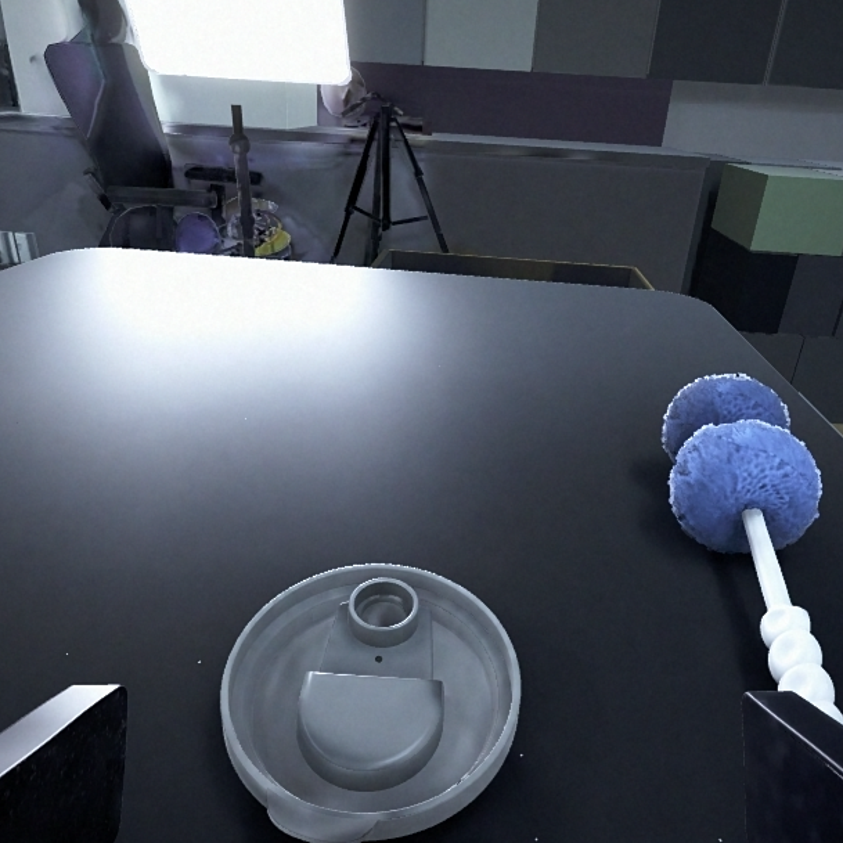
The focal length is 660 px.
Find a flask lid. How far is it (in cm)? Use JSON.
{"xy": [378, 727], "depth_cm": 18.2}
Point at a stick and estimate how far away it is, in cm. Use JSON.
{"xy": [735, 474], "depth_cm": 26.1}
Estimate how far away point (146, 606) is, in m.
0.239
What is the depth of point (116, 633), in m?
0.227
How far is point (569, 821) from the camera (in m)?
0.176
